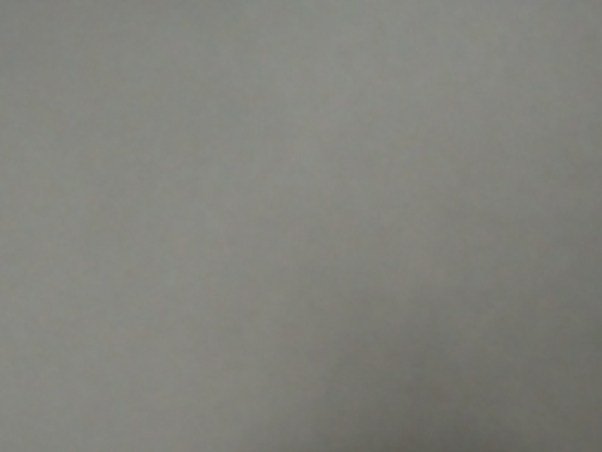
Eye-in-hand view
What's the straight distance from the spot at pixel <430, 200> over to the spot at pixel <98, 31> in inches? Leave out the unit.
Answer:
2.8
The spot at pixel <594, 213> is less than 4 inches from camera, true?
Answer:
no
depth from camera for the spot at pixel <98, 31>
Measure in inches. Leave out the unit.
Answer:
7.5
depth of the spot at pixel <430, 200>
Measure in inches. Leave out the unit.
Answer:
6.8
In three-dimensional space, how far apart are the spot at pixel <594, 213> and the spot at pixel <461, 323> in inches? Leave out the unit.
Answer:
1.2
How far off is the spot at pixel <406, 246> from whoever took this picture in inches? Leave out the unit.
Answer:
6.6
